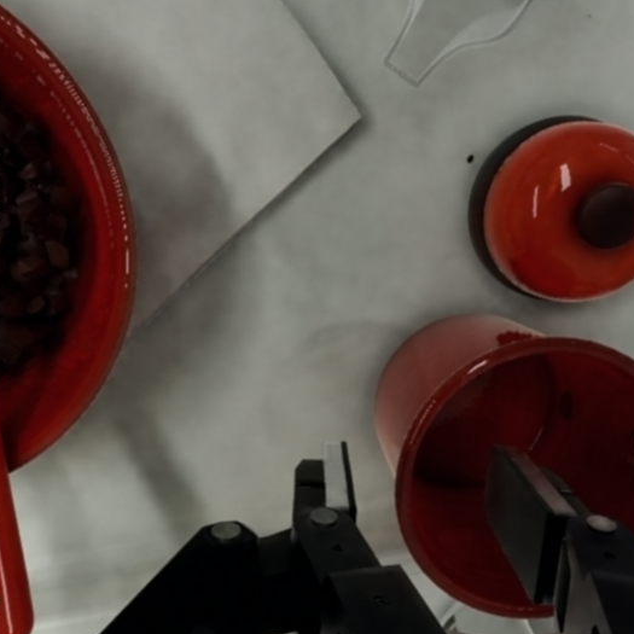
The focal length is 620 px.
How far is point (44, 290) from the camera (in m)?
0.236
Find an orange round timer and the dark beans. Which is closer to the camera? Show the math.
Orange round timer: at (604, 199), depth ~ 20.2 cm
Dark beans: at (12, 251), depth ~ 23.2 cm
Comparison: 20.2 < 23.2
Answer: orange round timer
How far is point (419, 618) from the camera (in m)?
0.086
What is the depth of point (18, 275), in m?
0.228
